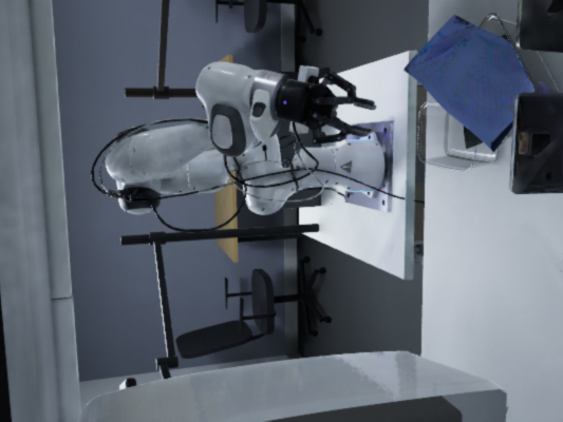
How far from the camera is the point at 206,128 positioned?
1.26 m

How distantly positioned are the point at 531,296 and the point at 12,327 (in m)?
0.71

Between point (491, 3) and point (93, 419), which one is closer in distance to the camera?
point (93, 419)

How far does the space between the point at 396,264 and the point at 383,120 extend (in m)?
0.40

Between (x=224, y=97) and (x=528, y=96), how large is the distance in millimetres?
670

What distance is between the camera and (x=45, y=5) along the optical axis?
23.97 inches

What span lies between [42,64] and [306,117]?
52.2 cm

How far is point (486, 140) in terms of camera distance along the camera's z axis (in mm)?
806

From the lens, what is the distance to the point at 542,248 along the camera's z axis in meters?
0.81

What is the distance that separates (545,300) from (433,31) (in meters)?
0.53

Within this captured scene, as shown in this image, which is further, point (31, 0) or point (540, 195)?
point (540, 195)

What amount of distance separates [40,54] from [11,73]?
6.02 inches

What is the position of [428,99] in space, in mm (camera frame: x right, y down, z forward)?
(281, -213, 1087)

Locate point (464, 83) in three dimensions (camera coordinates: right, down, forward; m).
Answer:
(0.270, -0.188, 0.839)

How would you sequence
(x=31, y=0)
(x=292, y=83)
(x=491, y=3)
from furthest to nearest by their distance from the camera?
(x=292, y=83) → (x=491, y=3) → (x=31, y=0)

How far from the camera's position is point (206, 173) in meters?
1.47

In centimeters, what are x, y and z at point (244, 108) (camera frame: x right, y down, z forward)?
(-7.0, -19.4, 106.8)

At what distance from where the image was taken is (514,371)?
0.89 m

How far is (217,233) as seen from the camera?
6.663 feet

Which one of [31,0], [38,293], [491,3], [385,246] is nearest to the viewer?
[38,293]

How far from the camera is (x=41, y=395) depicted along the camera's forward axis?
54.4 cm

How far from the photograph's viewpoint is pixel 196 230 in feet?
4.65

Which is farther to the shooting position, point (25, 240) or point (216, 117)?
point (216, 117)
